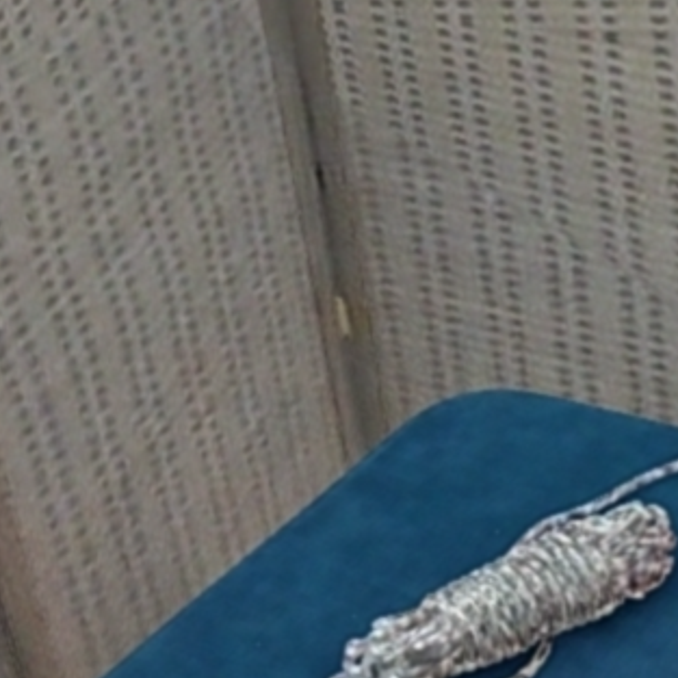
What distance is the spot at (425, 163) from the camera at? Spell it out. five feet
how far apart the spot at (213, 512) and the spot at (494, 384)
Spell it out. one foot
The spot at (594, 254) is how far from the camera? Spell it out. five feet
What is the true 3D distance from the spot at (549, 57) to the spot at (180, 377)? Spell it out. one foot
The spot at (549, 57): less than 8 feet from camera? yes
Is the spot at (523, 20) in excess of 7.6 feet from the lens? no
